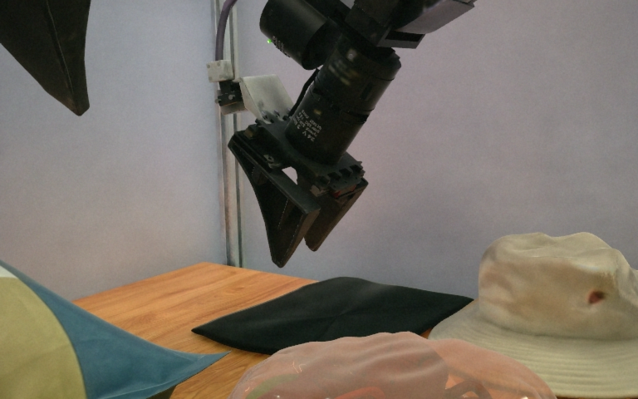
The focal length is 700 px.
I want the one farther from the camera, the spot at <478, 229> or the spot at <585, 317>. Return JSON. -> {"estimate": "spot at <478, 229>"}
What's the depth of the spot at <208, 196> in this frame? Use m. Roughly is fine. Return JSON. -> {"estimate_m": 1.12}
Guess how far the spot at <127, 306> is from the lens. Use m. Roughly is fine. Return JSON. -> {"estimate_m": 0.90}
